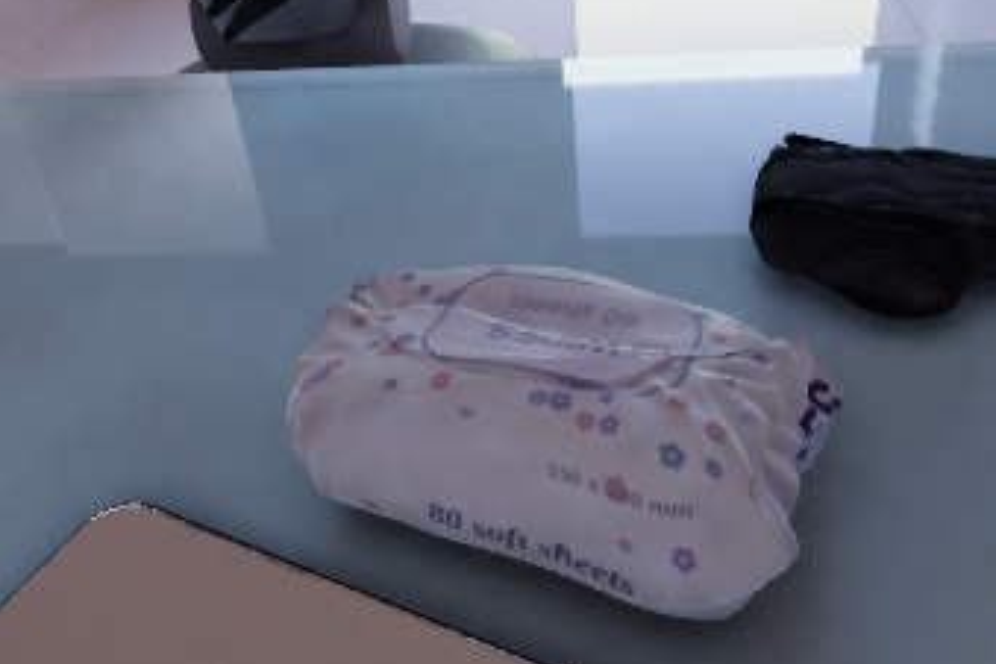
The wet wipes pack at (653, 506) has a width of 10.2 cm.
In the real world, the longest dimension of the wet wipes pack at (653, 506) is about 17.1 cm.
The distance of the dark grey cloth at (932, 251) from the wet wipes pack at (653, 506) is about 22.0 cm.
